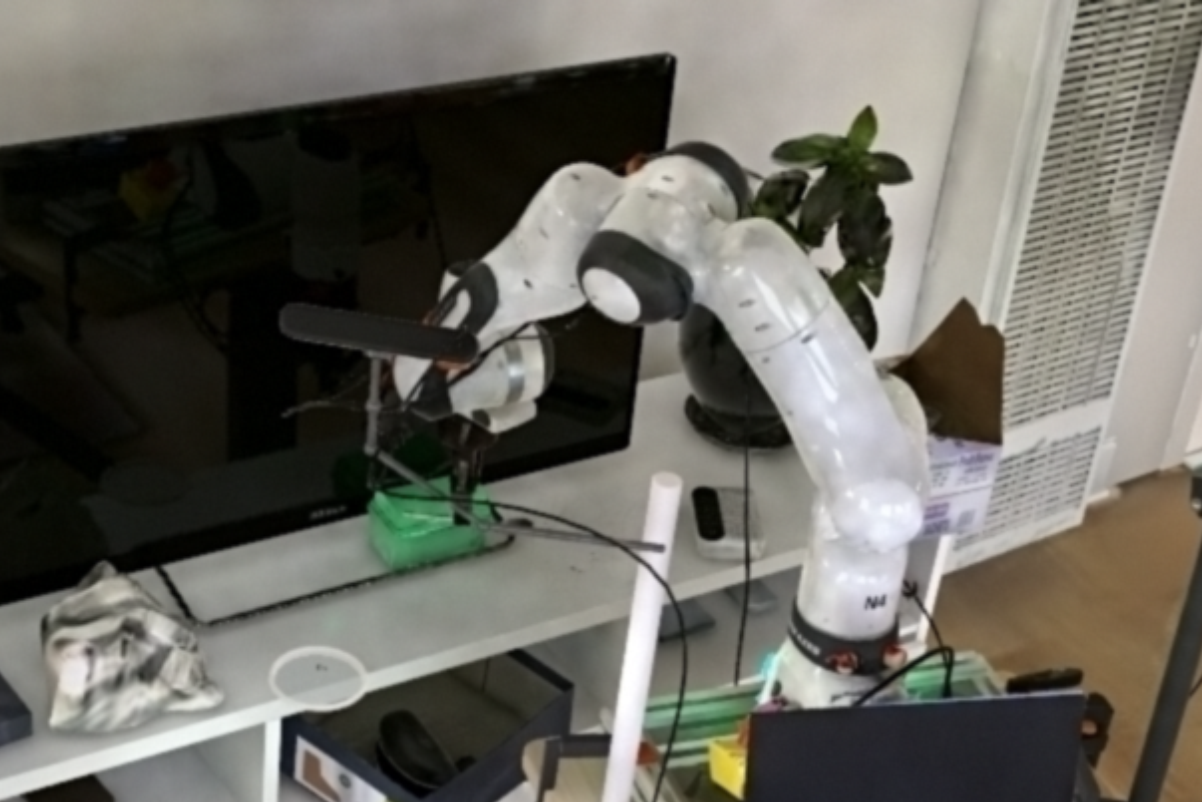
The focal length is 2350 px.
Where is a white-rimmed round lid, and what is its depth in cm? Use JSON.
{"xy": [331, 669], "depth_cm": 286.8}
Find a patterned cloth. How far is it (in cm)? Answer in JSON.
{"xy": [94, 669], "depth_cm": 267.8}
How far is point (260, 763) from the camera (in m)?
2.869
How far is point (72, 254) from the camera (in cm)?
261.6
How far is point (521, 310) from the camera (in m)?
2.503
